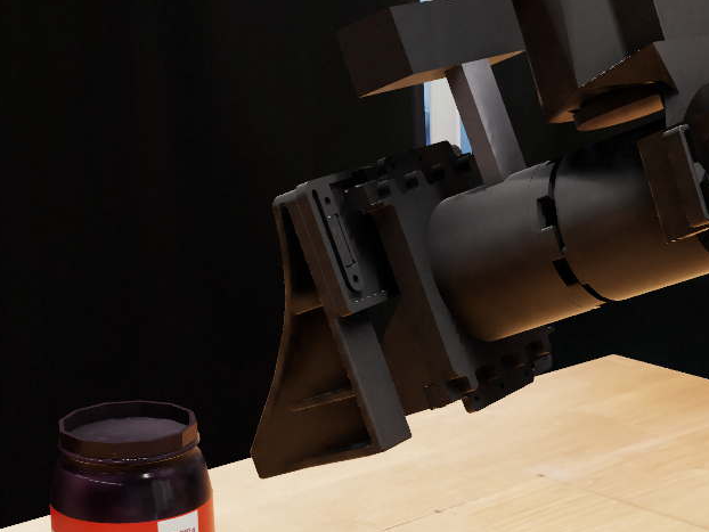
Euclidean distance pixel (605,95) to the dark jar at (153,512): 0.27m
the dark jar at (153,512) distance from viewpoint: 0.81m
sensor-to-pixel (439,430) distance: 1.24m
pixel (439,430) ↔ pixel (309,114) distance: 0.36m
